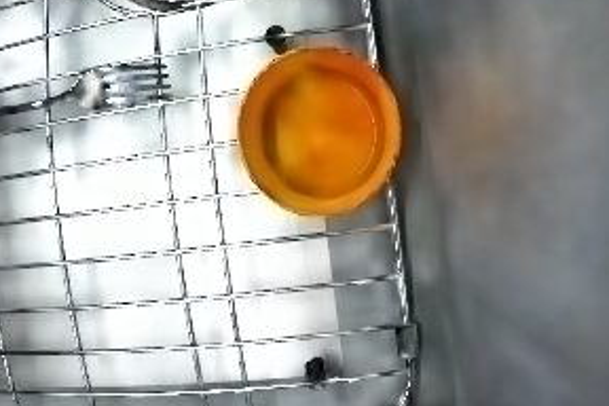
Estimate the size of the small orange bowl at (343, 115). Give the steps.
True size: about 8.0 cm
Opposite edges: (319, 46), (319, 217)
Size in the image = 217 - 46 = 171 px
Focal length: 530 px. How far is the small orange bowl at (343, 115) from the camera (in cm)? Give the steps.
Distance = focal length * true size / size in the image = 530 * 8.0 / 171 = 24.8 cm
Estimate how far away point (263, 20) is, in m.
0.31
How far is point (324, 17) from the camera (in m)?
0.30
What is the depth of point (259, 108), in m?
0.26
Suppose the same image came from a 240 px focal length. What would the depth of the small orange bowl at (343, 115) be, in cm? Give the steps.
Distance = focal length * true size / size in the image = 240 * 8.0 / 171 = 11.2 cm
